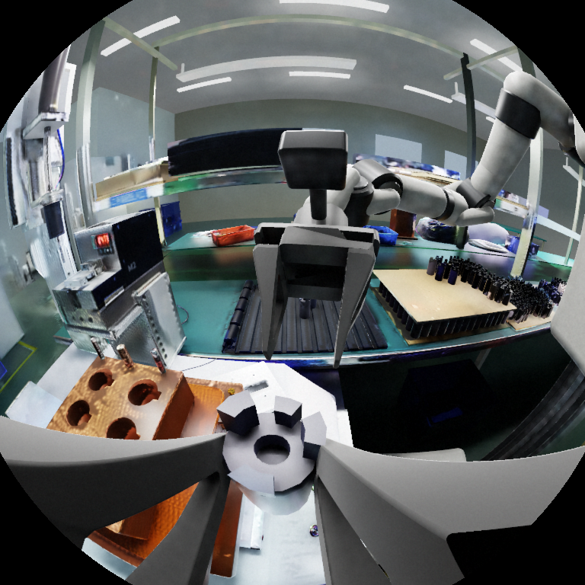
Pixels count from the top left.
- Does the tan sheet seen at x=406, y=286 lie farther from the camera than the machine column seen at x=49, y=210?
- Yep.
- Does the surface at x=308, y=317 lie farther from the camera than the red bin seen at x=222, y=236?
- Nope.
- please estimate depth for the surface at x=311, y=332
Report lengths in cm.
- Approx. 54.4 centimetres.
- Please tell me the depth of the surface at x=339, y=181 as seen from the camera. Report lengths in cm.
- Approx. 13.8 centimetres.
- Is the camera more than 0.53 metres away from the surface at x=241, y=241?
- Yep.
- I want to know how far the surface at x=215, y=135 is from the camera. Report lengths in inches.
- Approx. 18.1 inches.
